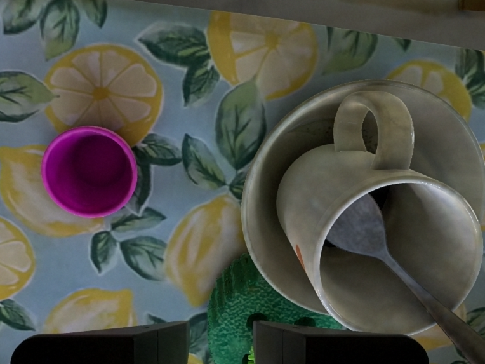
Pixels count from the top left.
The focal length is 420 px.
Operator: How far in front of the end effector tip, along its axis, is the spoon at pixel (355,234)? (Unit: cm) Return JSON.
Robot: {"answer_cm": 8.9}
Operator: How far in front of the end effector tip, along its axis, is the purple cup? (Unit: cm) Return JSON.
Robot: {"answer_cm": 12.4}
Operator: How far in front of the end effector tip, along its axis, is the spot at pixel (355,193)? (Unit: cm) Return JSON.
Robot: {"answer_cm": 2.3}
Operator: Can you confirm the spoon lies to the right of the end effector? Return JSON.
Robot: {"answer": true}
